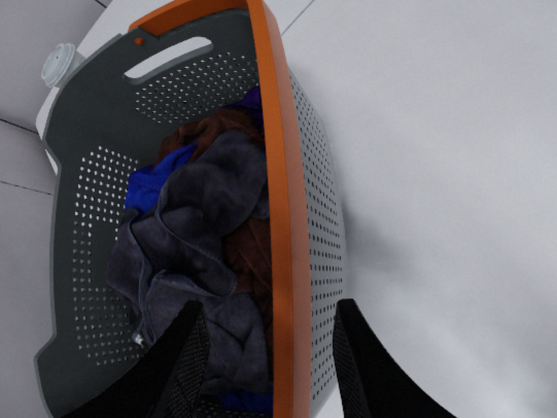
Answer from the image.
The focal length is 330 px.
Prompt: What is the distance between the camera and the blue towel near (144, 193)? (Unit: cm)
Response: Depth: 33.5 cm.

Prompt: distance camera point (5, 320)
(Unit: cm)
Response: It's about 30.5 cm away.

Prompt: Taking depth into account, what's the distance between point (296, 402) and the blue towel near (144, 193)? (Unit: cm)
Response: About 27.1 cm.

